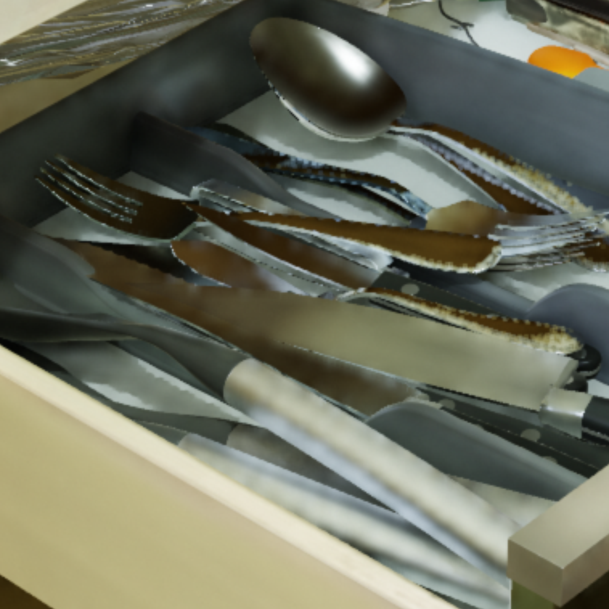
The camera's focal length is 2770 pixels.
What distance is there between the point at (132, 155) and the large knife at pixel (482, 355) in centimetres? Round it. Just the number.
Answer: 23
I'd like to know the distance between the point at (302, 299) and the point at (420, 5). (in centimetres) Round it. Just the number.
Answer: 30
I'd like the distance from the camera to the large knife at pixel (482, 355). (in centimetres) Round it. Just the number.
Answer: 111
